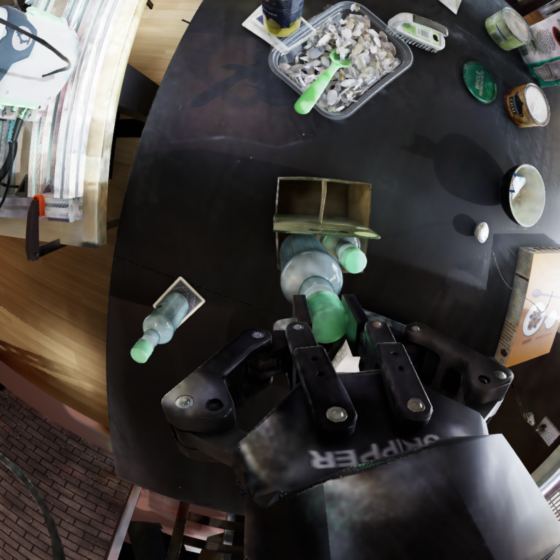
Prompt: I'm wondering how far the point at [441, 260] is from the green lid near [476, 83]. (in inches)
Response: Close to 13.9 in.

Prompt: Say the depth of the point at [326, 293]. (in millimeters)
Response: 162 mm or so.

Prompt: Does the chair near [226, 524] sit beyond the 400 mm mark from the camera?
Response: yes

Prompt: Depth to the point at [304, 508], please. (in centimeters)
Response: I'd estimate 3.6 cm.

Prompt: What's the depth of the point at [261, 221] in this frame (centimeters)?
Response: The point at [261, 221] sits about 42.4 cm away.

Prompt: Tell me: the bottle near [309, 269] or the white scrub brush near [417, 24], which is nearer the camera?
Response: Closer: the bottle

